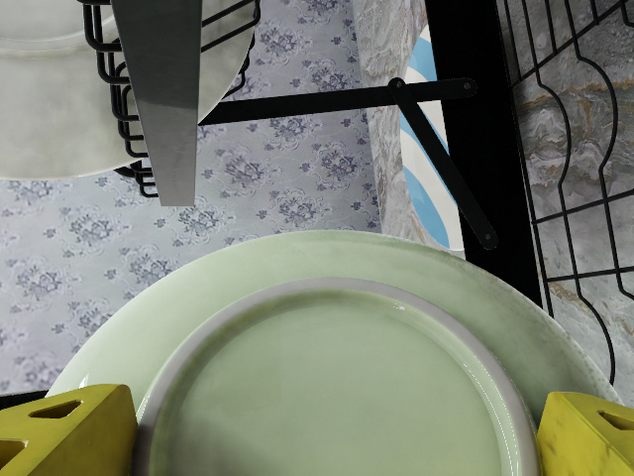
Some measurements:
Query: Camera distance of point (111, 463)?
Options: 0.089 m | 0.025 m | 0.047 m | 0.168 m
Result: 0.089 m
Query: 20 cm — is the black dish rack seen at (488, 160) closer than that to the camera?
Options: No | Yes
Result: No
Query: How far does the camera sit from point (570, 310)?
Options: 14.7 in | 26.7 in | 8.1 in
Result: 14.7 in
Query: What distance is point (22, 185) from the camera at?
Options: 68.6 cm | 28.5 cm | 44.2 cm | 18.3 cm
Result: 68.6 cm
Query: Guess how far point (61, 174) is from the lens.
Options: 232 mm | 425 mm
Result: 232 mm
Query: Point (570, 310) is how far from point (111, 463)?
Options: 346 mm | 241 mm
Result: 346 mm
